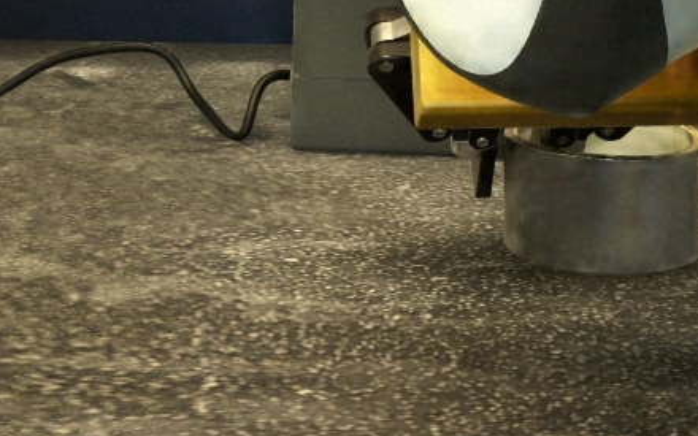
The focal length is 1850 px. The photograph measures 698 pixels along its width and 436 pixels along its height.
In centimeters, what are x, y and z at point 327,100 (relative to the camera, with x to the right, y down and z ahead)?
(-1.1, -5.9, 92.9)

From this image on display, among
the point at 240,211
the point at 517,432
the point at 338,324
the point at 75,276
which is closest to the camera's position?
the point at 517,432

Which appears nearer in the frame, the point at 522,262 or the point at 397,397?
the point at 397,397

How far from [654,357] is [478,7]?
24.1 cm

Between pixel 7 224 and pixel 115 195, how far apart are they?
61 millimetres

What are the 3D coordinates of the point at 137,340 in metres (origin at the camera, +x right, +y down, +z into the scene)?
(-0.078, 0.045, 0.687)

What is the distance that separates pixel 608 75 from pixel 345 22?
0.459 m

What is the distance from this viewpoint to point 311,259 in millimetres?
777

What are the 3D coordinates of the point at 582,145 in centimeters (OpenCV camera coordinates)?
(9.7, -3.0, 76.5)

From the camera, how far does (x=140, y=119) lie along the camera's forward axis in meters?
1.000

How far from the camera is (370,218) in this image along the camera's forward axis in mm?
833

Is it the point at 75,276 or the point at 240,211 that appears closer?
the point at 75,276

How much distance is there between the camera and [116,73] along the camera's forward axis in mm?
1106

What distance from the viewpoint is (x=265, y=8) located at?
118.2 cm

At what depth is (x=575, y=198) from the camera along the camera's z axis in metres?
0.750

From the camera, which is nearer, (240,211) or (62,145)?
(240,211)

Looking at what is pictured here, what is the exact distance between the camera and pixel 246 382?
64.8cm

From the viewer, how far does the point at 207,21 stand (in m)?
1.186

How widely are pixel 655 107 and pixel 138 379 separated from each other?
203mm

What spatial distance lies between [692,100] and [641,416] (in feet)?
0.355

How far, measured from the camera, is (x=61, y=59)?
3.337 feet

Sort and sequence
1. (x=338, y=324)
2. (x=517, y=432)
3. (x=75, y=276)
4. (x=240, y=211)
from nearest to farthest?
(x=517, y=432) < (x=338, y=324) < (x=75, y=276) < (x=240, y=211)

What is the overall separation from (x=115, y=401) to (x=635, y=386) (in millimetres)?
180
